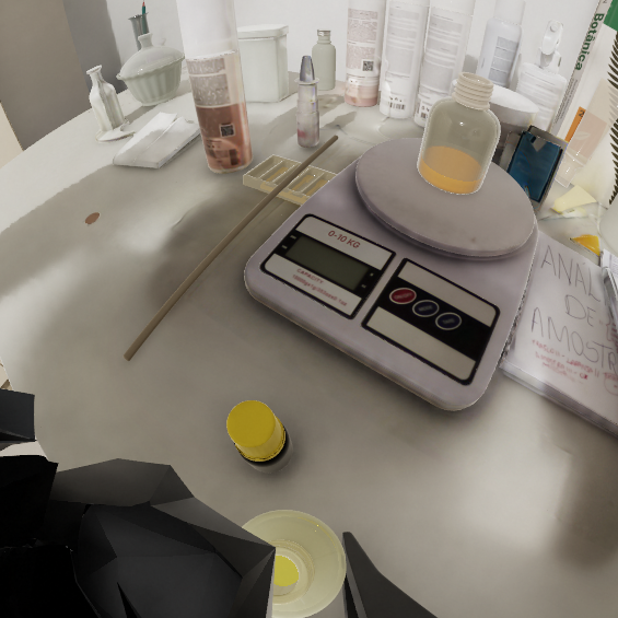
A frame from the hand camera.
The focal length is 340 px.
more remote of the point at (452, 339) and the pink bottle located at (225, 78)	the pink bottle located at (225, 78)
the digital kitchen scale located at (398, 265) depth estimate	0.21 meters
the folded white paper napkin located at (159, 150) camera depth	0.34 meters
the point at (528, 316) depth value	0.20 meters
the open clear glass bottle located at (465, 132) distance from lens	0.19 meters
